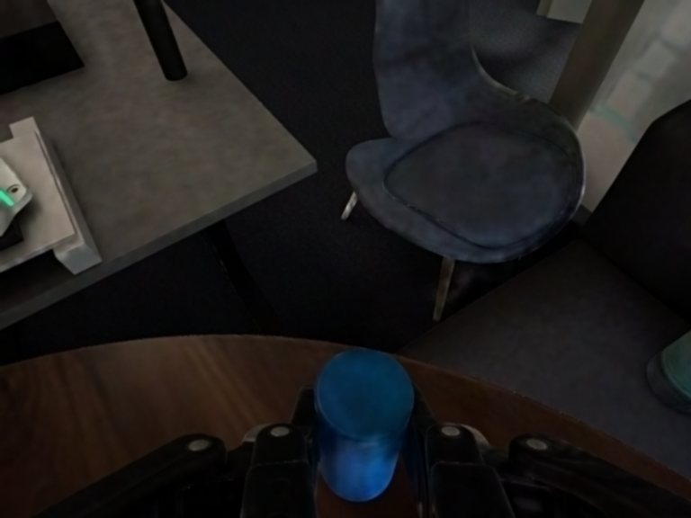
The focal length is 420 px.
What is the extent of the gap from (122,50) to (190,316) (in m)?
0.860

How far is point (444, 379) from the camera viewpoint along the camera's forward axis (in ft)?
0.689

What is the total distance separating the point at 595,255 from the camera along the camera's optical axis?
3.584 ft

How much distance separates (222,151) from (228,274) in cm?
77.9

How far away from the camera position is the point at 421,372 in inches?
8.35

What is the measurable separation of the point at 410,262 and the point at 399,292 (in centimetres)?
14.0

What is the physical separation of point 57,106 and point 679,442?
1.364m

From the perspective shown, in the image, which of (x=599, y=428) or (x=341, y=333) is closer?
(x=599, y=428)

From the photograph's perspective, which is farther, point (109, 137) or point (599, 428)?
point (599, 428)

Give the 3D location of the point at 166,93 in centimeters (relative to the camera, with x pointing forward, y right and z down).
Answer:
(77.9, -33.5, -30.8)

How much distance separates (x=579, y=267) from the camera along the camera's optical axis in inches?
42.27

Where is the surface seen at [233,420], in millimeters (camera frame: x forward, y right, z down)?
(202, -54, 78)

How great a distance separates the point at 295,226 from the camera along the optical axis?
1.660m

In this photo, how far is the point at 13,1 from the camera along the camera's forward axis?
0.814m

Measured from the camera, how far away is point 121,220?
60.6cm

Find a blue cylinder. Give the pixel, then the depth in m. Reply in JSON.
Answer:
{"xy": [366, 445], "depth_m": 0.113}

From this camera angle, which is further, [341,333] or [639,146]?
[341,333]

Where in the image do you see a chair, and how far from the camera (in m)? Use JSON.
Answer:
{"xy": [491, 151], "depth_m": 1.211}

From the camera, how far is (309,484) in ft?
0.235
